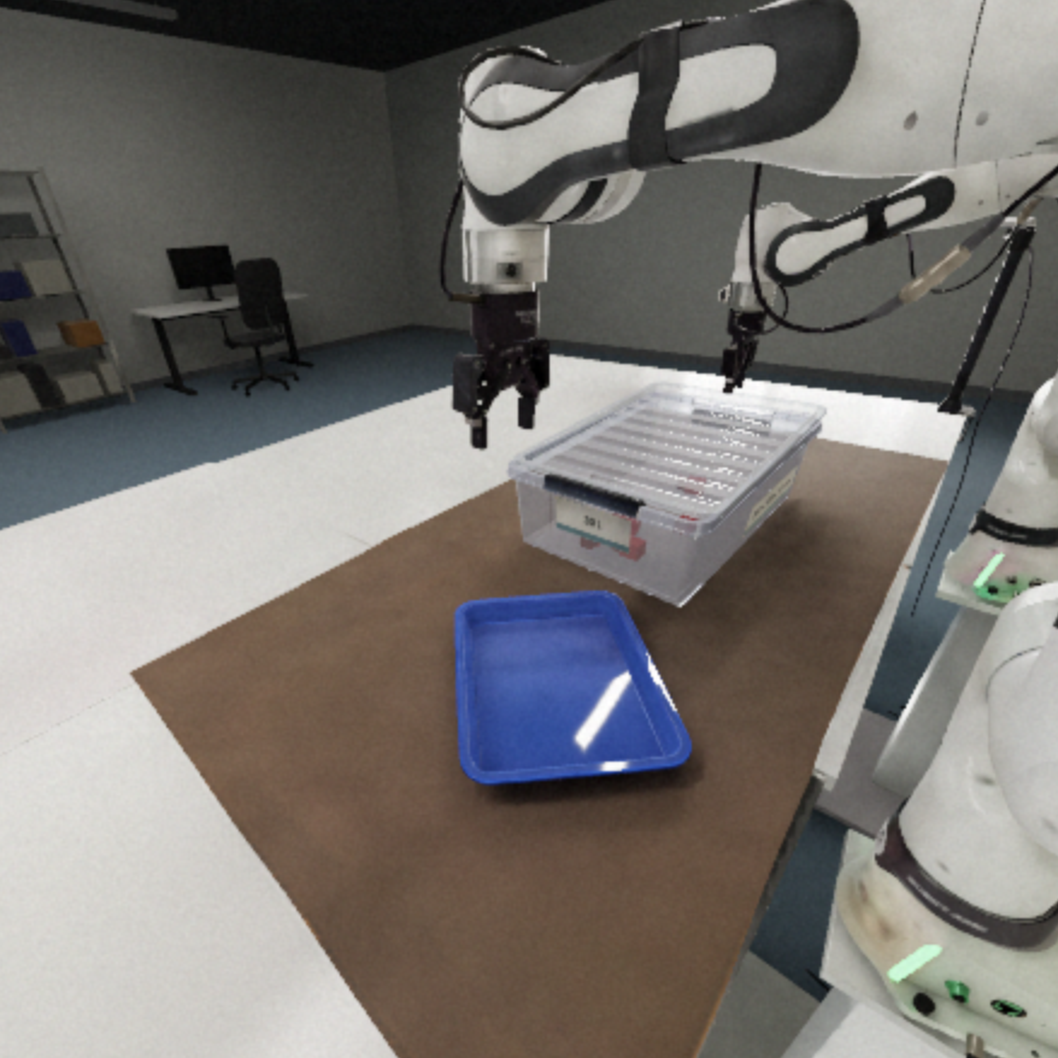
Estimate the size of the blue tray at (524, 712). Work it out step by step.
Real span: about 26.9 cm
Opposite edges: (455, 694), (660, 677)
Span in the image = sqrt((660 - 455)^2 + (694 - 677)^2) = 206 px
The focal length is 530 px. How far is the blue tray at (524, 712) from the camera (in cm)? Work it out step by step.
Depth = focal length * real span / span in the image = 530 * 26.9 / 206 = 69.2 cm
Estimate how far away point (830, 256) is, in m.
0.915
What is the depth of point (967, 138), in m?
0.292
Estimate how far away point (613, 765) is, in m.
0.588
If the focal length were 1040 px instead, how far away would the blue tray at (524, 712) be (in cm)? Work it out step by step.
Depth = focal length * real span / span in the image = 1040 * 26.9 / 206 = 135.8 cm
